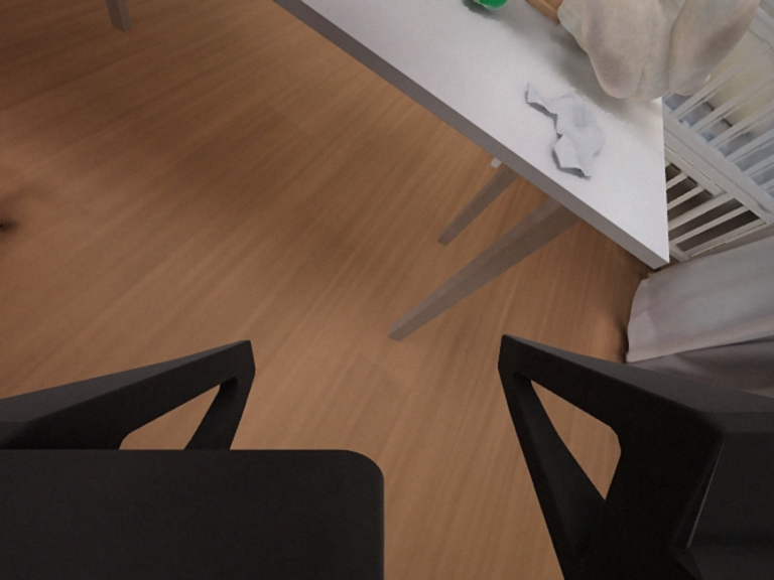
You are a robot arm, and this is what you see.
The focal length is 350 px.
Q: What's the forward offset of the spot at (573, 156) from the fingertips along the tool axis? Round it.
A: 13 in
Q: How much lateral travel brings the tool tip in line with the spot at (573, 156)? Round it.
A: 9 in right
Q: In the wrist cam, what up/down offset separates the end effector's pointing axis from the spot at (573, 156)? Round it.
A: 2 in up
